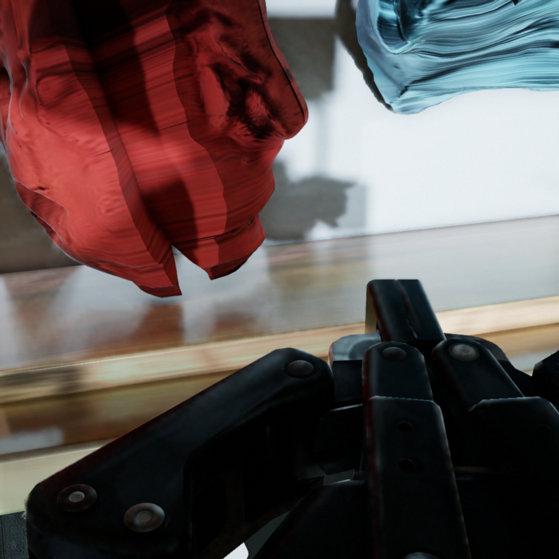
What's the distance to the spot at pixel (x=505, y=101) from the camera position?
A: 74.1 centimetres
B: 21.4 centimetres
C: 39.8 centimetres
C

Report the depth value at the spot at pixel (x=428, y=131).
A: 39.2 centimetres
B: 66.7 centimetres
A

Which is closest to the camera between the spot at pixel (x=111, y=467) and the spot at pixel (x=285, y=247)?
A: the spot at pixel (x=111, y=467)
B: the spot at pixel (x=285, y=247)
A

Find the distance between the spot at pixel (x=182, y=122) and the camera.
A: 49.1 centimetres
B: 27.2 centimetres
B

Not the pixel distance, the real one: how far is the spot at pixel (x=293, y=375) from the spot at pixel (x=285, y=247)?
A: 12.1 centimetres
B: 26.4 centimetres
C: 5.5 centimetres
B

How much more depth does the spot at pixel (x=393, y=150) have than the spot at pixel (x=293, y=375)?
A: 16.4 centimetres
B: 27.1 centimetres
C: 73.5 centimetres
D: 44.6 centimetres
B

I need the actual distance from the spot at pixel (x=505, y=101) to the spot at pixel (x=182, y=122), not the on-screen one.
A: 106.0 centimetres
B: 22.2 centimetres
C: 48.5 centimetres
B

Can you estimate how far the spot at pixel (x=393, y=150) is from the spot at pixel (x=111, y=467)?
A: 152.0 centimetres
B: 32.6 centimetres
C: 70.4 centimetres
D: 15.1 centimetres
B

